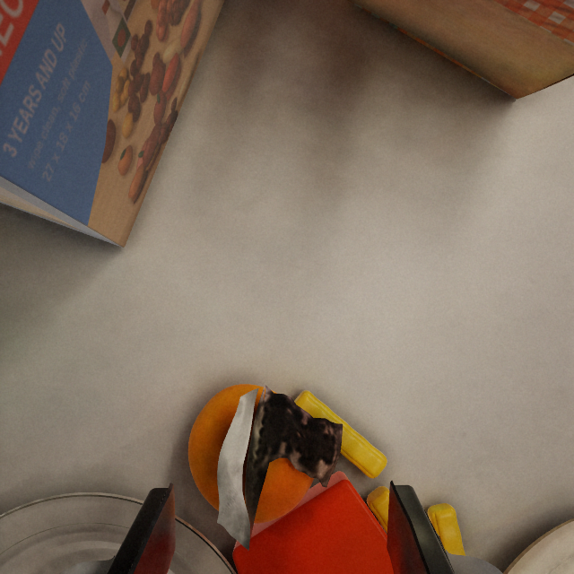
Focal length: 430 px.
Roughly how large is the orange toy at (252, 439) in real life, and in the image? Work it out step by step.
Physical span ≈ 5.7 cm
Endpoints: (215, 394), (301, 499)
Span in the image = sqrt((301 - 215)^2 + (499 - 394)^2) = 136 px
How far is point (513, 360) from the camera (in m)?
0.226
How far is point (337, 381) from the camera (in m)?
0.220
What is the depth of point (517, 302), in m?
0.229
